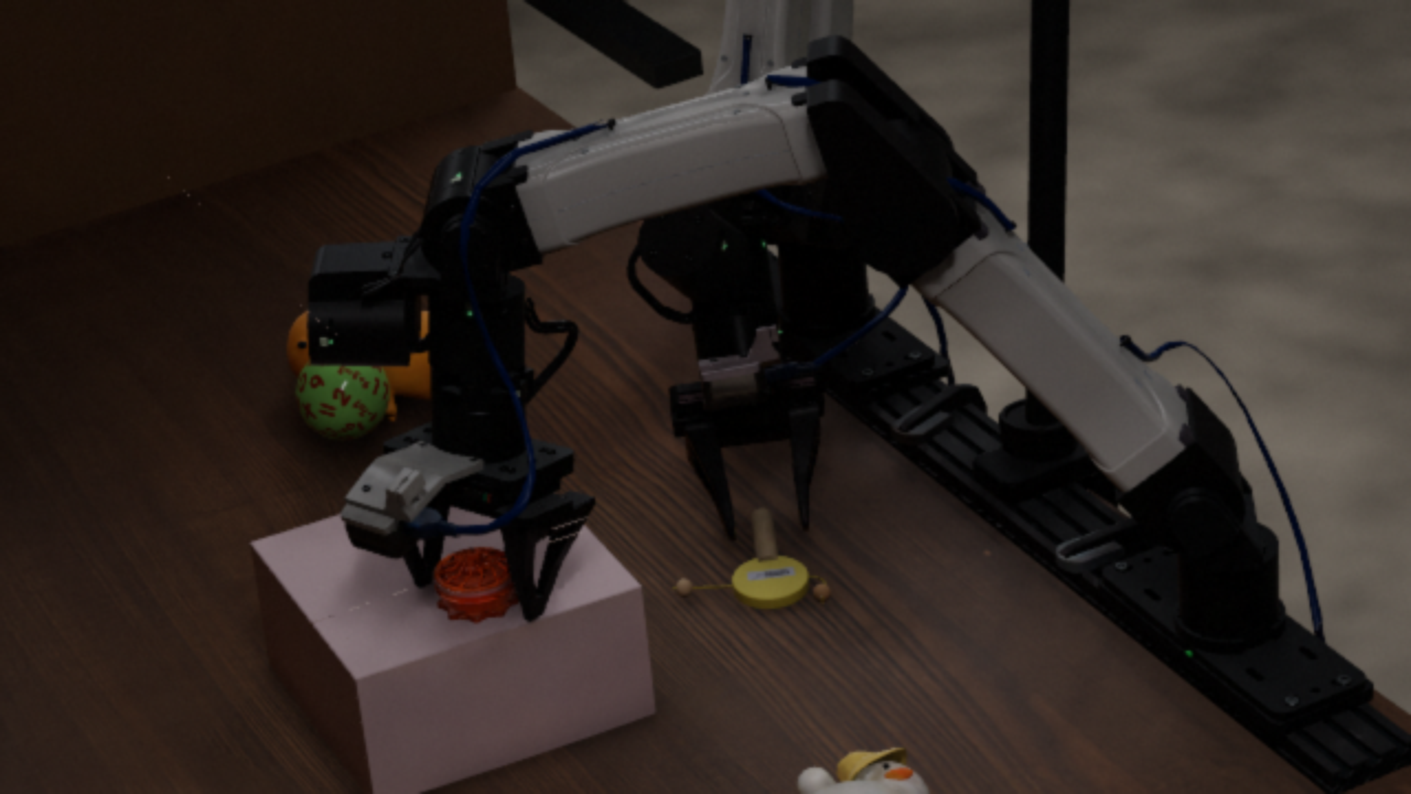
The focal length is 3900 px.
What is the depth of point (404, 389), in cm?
280.2
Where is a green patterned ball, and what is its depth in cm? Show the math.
Position in the image: (331, 413)
Endpoints: (298, 399), (387, 405)
Apparent size = sqrt((387 - 298)^2 + (405 - 399)^2) = 89 px
Physical size ≈ 6.3 cm
Distance = focal length * physical size / apparent size = 3900 * 6.3 / 89 = 276.1 cm
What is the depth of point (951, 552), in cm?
258.3
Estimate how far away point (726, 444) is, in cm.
263.8
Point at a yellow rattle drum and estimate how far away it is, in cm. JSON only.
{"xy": [761, 589], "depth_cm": 254.4}
